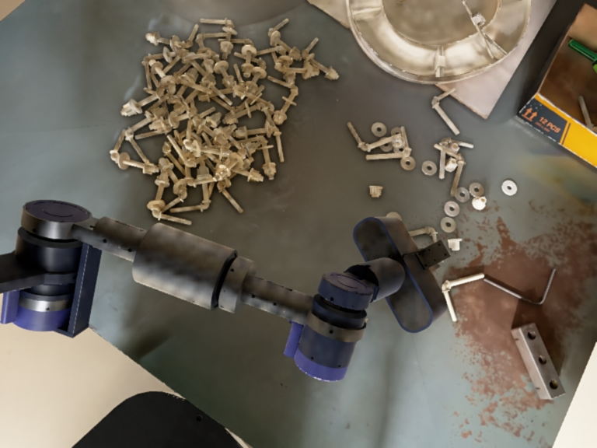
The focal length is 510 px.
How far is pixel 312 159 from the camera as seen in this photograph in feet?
3.011

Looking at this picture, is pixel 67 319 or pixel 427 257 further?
pixel 427 257

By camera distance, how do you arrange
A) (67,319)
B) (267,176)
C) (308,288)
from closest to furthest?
1. (67,319)
2. (308,288)
3. (267,176)

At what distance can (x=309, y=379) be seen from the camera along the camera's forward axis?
0.795 m

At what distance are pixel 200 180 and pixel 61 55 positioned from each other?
35.6 centimetres

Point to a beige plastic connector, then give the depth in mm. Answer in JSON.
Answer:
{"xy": [123, 163], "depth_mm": 848}

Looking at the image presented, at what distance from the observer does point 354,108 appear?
3.168 ft

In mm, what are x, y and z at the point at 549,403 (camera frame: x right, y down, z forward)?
(415, 296, 837)

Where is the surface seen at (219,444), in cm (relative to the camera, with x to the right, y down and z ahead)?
(-17.2, 48.1, 110.5)

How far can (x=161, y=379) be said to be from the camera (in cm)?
76.3

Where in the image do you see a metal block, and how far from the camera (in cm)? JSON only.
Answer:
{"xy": [536, 362], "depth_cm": 82.4}

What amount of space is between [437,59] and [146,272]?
0.733 meters

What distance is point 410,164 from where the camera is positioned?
3.097ft

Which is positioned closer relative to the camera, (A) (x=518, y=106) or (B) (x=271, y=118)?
(B) (x=271, y=118)

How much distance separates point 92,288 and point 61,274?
0.045 metres

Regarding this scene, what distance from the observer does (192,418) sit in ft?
3.654

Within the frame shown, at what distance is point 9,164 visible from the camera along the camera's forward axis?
835mm

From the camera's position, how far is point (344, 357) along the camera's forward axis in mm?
530

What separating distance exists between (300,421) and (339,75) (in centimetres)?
63.3
